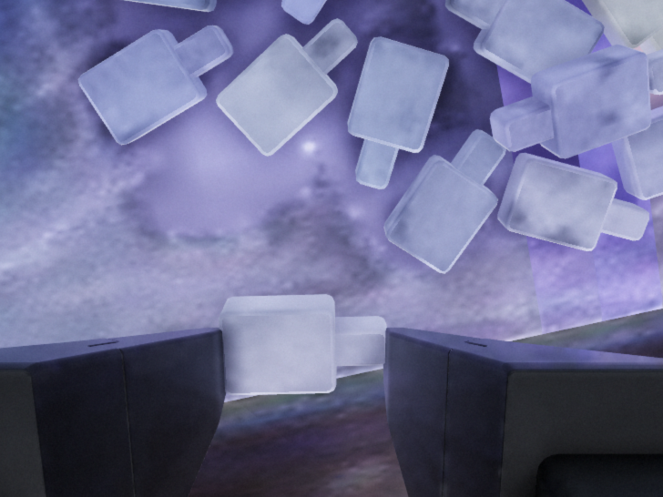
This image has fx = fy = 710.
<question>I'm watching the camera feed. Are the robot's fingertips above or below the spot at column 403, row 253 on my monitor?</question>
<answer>The robot's fingertips appear below the spot at column 403, row 253 in the image.</answer>
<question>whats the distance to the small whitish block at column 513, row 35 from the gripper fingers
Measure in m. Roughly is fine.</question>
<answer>About 0.08 metres straight-line.</answer>
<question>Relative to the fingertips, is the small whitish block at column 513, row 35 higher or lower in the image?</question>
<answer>In the image, the small whitish block at column 513, row 35 appears higher than the fingertips.</answer>
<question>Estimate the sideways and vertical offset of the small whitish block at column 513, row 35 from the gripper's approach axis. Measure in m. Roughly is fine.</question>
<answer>Shift 0.04 metres right and 0.06 metres up.</answer>
